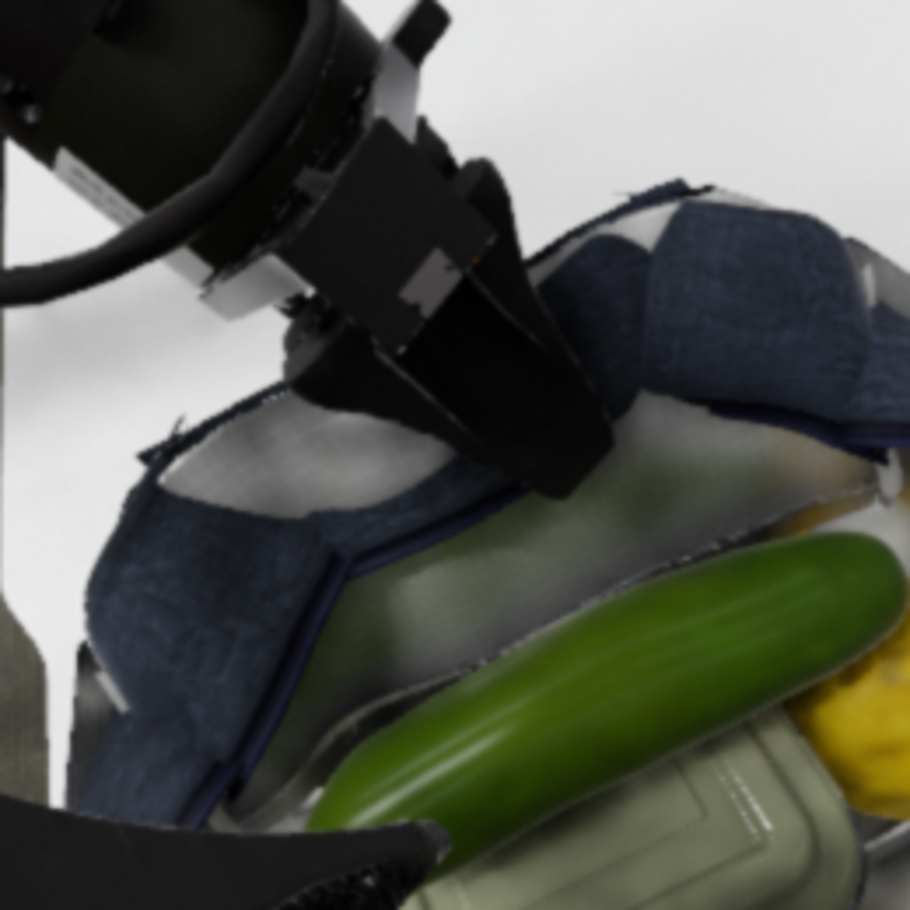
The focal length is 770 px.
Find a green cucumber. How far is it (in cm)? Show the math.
Position in the image: (516, 747)
Edges: (561, 620), (640, 769)
Span in the image = √((640 - 561)² + (769 - 620)²) = 169 px
Real span ≈ 4.2 cm
Distance from the camera = focal length · real span / span in the image = 770 · 4.2 / 169 = 19.1 cm
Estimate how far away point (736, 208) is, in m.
0.172
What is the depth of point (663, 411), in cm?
19.2
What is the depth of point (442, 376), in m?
0.163
